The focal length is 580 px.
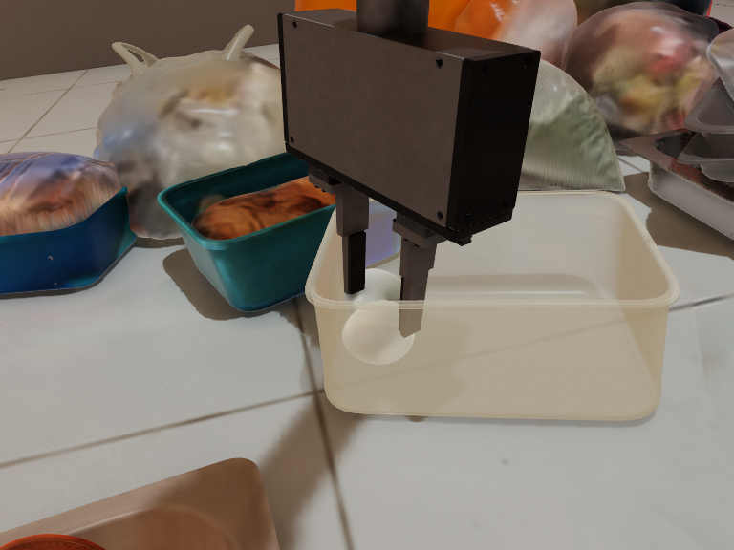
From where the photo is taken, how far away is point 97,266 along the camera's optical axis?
0.534 m

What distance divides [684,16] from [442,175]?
526mm

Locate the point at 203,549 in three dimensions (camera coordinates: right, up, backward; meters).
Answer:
(-0.074, -0.124, -0.262)

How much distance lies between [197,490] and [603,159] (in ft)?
1.654

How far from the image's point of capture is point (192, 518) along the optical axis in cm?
25.6

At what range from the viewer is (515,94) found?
0.842 ft

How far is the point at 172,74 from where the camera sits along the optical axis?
0.578 meters

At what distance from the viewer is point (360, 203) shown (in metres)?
0.372

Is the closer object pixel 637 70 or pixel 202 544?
pixel 202 544

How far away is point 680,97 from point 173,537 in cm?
64.1

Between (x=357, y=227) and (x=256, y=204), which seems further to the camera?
(x=256, y=204)

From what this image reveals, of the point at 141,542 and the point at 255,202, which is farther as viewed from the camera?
the point at 255,202

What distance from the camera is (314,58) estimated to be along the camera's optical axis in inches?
12.50

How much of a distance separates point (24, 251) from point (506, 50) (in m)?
0.440

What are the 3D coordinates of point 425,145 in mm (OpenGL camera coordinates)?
(27, 60, -269)

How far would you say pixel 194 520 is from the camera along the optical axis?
0.256 m

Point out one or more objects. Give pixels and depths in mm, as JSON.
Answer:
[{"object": "blue tray", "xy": [85, 252], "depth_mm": 513}]

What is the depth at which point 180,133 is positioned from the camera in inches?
21.69
